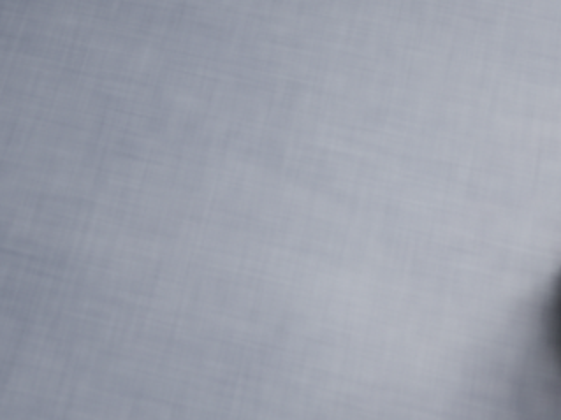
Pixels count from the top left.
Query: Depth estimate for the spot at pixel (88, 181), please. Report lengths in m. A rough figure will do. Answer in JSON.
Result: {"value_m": 0.27}
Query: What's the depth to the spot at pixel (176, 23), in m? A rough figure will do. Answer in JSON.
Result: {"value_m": 0.30}
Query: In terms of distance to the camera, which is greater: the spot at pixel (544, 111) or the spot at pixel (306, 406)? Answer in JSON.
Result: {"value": "spot at pixel (544, 111)"}
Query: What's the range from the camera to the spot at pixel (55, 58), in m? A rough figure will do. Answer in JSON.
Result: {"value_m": 0.29}
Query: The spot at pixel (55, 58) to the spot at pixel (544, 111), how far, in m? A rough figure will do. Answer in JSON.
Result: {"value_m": 0.17}
